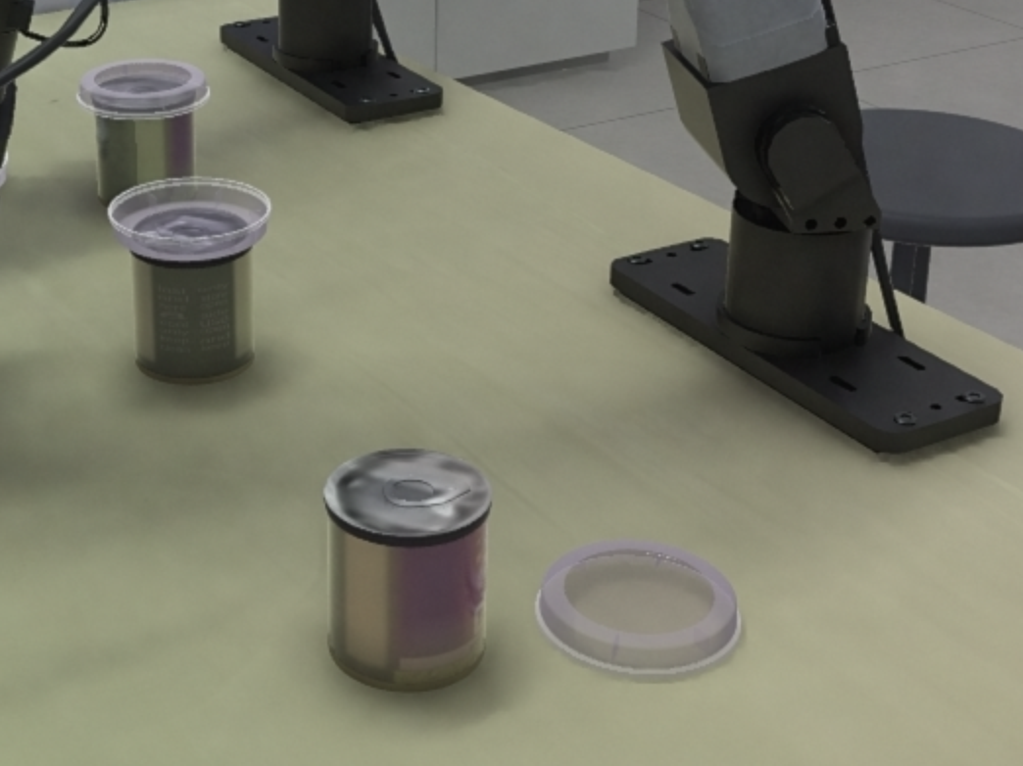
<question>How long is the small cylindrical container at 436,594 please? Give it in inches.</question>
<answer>3 in</answer>
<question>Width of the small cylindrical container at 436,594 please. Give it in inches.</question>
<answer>2 in</answer>
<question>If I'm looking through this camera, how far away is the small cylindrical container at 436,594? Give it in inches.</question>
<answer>25 in</answer>
